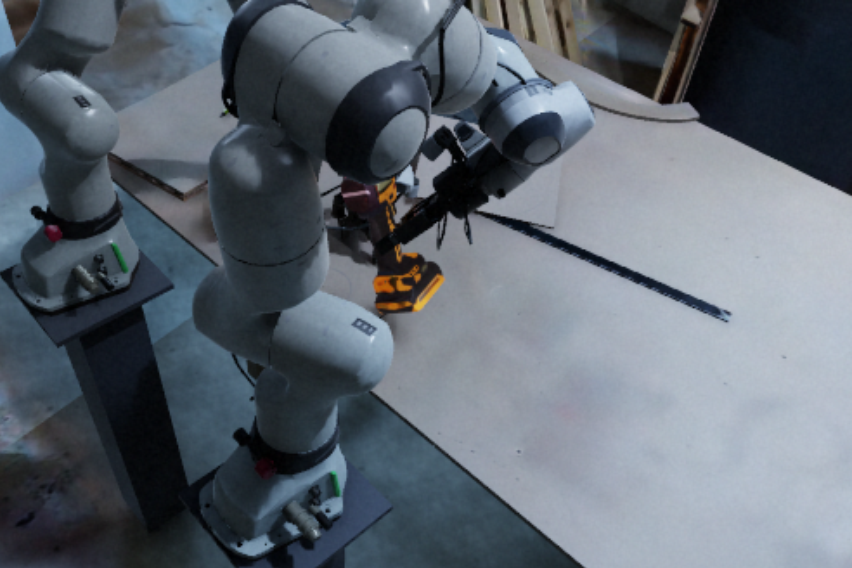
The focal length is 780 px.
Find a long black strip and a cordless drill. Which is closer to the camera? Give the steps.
Long black strip: at (561, 245), depth: about 163.0 cm
Cordless drill: at (406, 288), depth: about 119.0 cm
Comparison: 119.0 < 163.0
Closer to the camera: cordless drill
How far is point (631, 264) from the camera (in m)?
1.613
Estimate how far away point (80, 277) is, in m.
1.350
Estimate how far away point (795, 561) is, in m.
1.180
